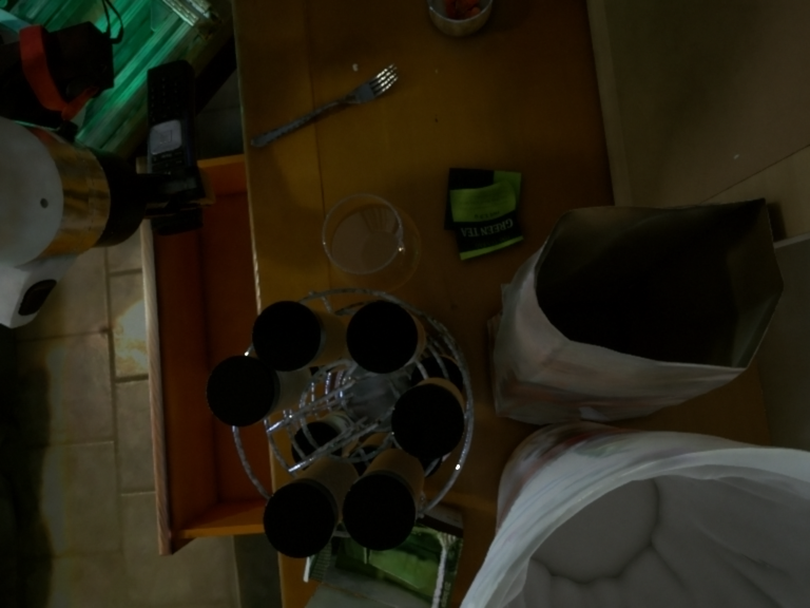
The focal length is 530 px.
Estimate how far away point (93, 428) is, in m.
1.527
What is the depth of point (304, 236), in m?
0.581
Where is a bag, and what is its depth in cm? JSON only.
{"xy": [697, 325], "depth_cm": 40.0}
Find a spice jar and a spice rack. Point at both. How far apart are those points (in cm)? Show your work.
Spice jar: at (371, 520), depth: about 31.9 cm
Spice rack: at (363, 391), depth: about 55.2 cm
Offset across the image: about 4.6 cm
Depth offset = 55.2 - 31.9 = 23.3 cm
Straight-line distance = sqrt(offset across the image^2 + depth offset^2) = sqrt(4.6^2 + 23.3^2) = 23.7 cm
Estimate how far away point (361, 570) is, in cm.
49.9
